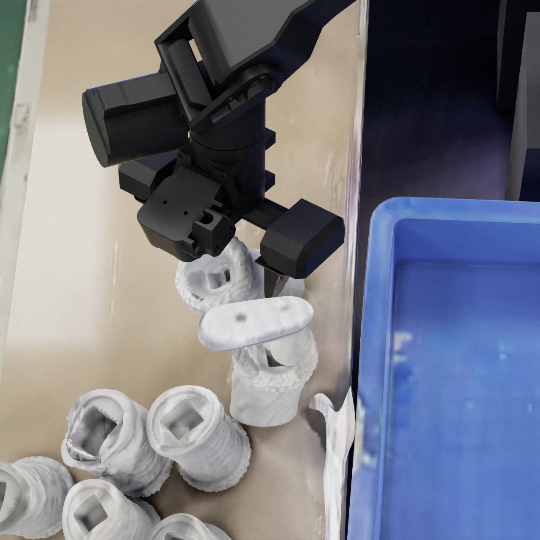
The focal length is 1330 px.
the spot at pixel (380, 522) camera distance = 1.166 m
the spot at pixel (517, 74) vs the spot at pixel (228, 429) nearer camera = The spot at pixel (228, 429)
closer to camera (the spot at pixel (452, 434) vs the spot at pixel (253, 168)) = The spot at pixel (253, 168)
the white scrap @ (333, 466) depth value = 1.090 m
